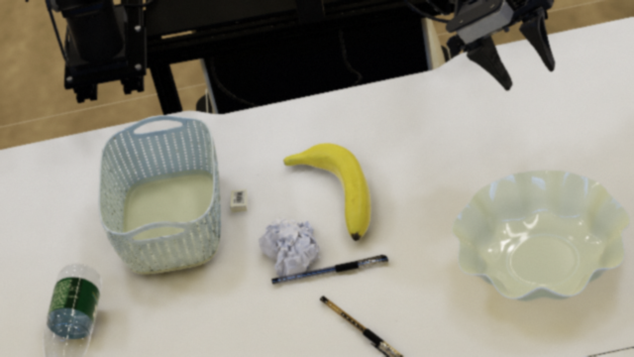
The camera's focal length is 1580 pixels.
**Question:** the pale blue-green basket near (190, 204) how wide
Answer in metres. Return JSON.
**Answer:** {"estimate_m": 0.16}

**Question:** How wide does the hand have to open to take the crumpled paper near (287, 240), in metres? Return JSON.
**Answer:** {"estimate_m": 0.07}

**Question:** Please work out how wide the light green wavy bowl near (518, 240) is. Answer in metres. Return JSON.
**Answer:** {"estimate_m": 0.20}

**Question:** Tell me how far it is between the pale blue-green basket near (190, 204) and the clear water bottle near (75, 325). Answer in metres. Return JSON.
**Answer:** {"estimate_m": 0.28}

